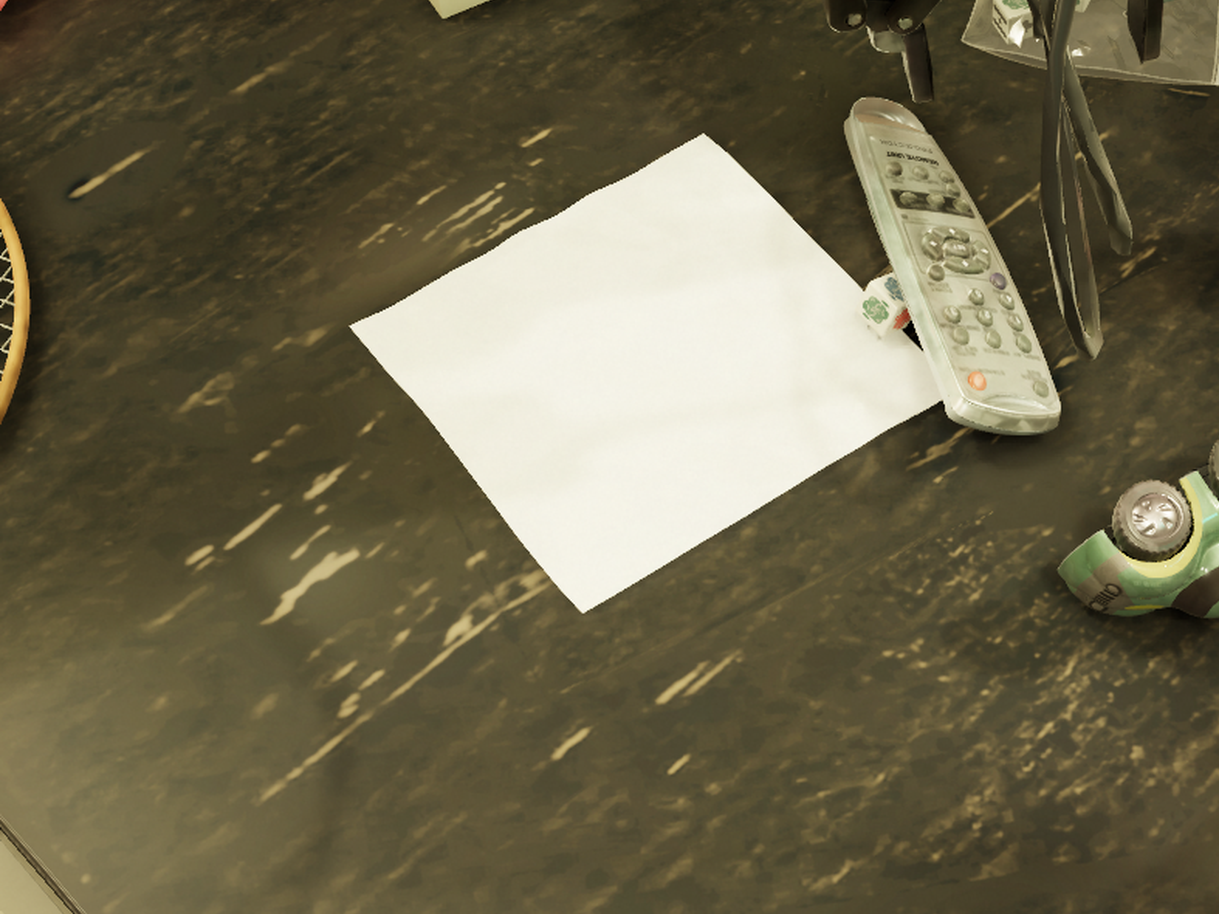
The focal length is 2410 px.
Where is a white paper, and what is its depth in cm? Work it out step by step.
Position in the image: (649, 398)
Opposite edges: (468, 469), (828, 254)
Apparent size = sqrt((828 - 468)**2 + (469 - 254)**2) = 419 px
True size ~ 16.4 cm
Distance from the camera = focal length * true size / apparent size = 2410 * 16.4 / 419 = 94.3 cm
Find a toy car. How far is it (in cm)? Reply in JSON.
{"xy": [1208, 541], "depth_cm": 79.5}
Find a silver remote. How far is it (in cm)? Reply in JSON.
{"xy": [978, 305], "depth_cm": 88.9}
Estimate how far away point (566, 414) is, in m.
0.893
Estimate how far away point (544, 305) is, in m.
0.926
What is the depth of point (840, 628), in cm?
83.3
